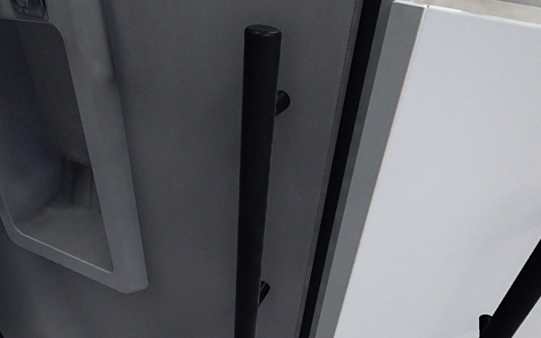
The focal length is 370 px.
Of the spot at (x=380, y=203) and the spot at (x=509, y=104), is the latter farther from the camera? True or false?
False
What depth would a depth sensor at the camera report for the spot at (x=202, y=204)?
Around 199 mm
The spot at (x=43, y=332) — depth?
Around 384 mm
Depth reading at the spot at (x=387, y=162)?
Around 183 mm
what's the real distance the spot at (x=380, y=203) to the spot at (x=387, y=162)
Around 25 mm
